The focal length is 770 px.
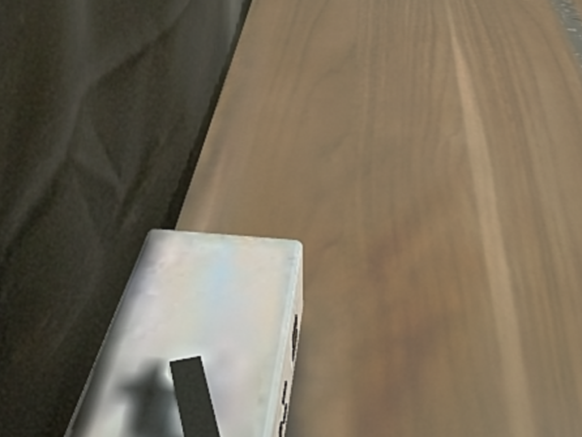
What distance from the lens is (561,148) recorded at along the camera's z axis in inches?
19.56

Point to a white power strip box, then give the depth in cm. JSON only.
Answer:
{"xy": [223, 308], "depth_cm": 31.7}

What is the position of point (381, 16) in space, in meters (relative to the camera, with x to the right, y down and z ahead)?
(0.077, -0.171, 0.644)

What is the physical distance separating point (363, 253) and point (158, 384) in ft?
0.528

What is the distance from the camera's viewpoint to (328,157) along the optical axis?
0.484 m

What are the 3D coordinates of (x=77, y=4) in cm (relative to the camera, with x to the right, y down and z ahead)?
(-11.0, -11.1, 38.3)

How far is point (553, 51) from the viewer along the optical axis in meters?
0.599

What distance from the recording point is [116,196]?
45.1cm

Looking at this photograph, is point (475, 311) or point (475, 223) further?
point (475, 223)

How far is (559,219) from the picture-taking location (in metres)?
0.442

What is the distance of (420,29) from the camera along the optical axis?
2.054 feet

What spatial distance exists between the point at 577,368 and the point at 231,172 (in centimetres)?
21.8

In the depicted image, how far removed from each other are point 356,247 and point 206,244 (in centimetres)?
10.3

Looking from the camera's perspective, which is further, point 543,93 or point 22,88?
point 543,93

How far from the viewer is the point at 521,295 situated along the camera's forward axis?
39.5 centimetres

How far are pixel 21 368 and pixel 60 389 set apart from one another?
0.049 metres

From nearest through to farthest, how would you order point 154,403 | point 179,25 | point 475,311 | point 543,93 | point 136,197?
point 154,403 → point 475,311 → point 136,197 → point 179,25 → point 543,93

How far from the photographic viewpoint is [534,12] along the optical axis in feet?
2.144
